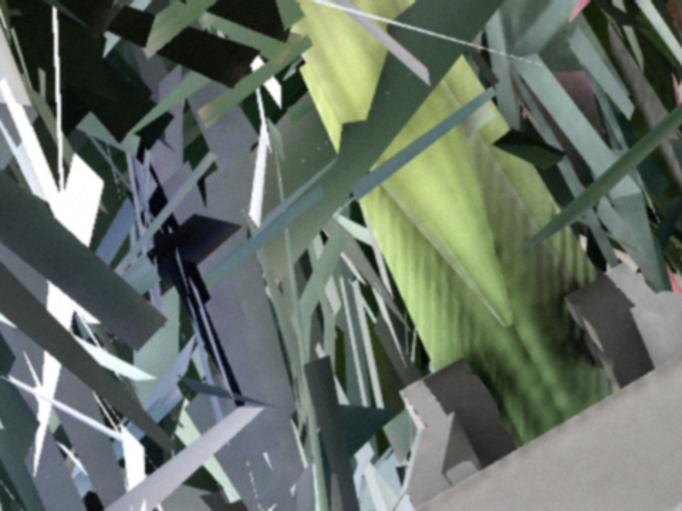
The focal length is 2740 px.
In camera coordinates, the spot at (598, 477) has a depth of 491 millimetres.
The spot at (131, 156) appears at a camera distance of 542 millimetres.
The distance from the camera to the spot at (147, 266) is 546 millimetres.
